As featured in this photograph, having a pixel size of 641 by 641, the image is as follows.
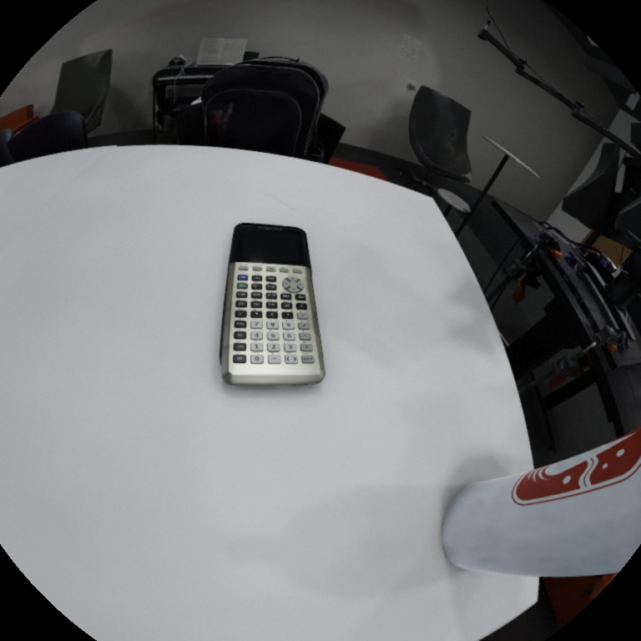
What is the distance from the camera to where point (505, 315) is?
162.9cm

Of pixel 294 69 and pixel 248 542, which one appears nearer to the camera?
pixel 248 542

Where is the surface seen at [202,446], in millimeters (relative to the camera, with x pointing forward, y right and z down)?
(171, -87, 93)

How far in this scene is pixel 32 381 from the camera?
0.141 m

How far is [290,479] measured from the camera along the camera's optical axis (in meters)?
0.174

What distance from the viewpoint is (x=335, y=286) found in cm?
29.5

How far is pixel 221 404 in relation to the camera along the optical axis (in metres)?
0.193

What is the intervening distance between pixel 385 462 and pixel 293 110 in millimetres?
629

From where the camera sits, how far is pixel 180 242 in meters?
0.277

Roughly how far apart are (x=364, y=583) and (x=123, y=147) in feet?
2.637

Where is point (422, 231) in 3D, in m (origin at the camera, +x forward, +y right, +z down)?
(0.429, 0.178, -0.155)

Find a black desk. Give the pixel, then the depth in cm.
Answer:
[554,257], 36.9 cm

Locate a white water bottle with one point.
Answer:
(527, 533)

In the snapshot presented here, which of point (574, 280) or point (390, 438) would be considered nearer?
point (390, 438)

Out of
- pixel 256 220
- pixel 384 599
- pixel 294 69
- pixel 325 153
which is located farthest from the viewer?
pixel 325 153

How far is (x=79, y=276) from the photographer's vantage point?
21.4 centimetres

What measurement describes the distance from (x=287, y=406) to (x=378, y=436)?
0.265 ft

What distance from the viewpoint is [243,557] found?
0.428 feet

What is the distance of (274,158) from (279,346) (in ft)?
1.407
